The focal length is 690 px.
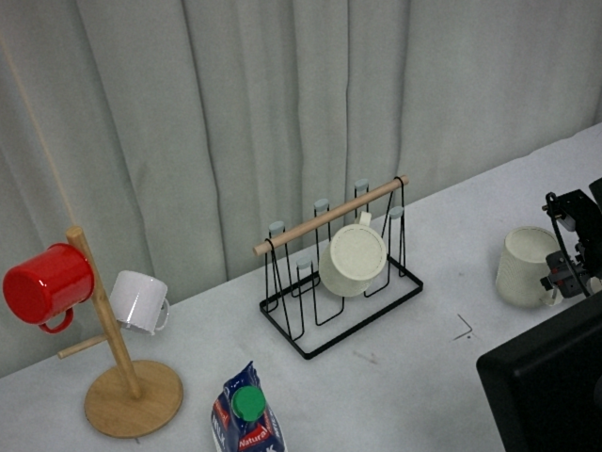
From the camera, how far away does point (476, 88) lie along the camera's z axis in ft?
3.859

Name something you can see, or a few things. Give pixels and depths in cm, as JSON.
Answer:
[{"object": "cream mug", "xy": [345, 259], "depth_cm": 94.5}, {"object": "red mug", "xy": [51, 276], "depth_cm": 71.5}, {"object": "white mug", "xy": [140, 292], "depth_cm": 88.1}, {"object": "wooden mug tree", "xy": [138, 411], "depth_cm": 93.6}, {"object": "black wire cup rack", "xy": [308, 260], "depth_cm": 93.1}]

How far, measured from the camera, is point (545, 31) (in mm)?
1164

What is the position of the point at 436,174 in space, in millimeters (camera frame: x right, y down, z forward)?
(248, -93, 1255)

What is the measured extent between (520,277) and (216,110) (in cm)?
49.8

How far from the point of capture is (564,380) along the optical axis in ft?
1.608

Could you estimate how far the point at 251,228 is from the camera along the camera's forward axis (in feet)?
3.598

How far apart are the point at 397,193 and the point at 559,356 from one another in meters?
0.754

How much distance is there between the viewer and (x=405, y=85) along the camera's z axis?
3.579ft

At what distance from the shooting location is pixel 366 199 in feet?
3.213

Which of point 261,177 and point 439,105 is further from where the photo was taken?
point 439,105

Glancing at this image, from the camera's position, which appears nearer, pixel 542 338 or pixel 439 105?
pixel 542 338

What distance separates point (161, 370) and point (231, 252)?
0.734ft

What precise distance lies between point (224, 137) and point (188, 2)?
20.1 centimetres

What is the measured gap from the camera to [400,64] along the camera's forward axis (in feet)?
3.476

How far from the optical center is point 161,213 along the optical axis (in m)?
0.989

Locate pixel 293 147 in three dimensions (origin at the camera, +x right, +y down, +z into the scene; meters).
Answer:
(-0.011, -0.120, 1.049)

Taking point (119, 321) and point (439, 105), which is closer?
point (119, 321)
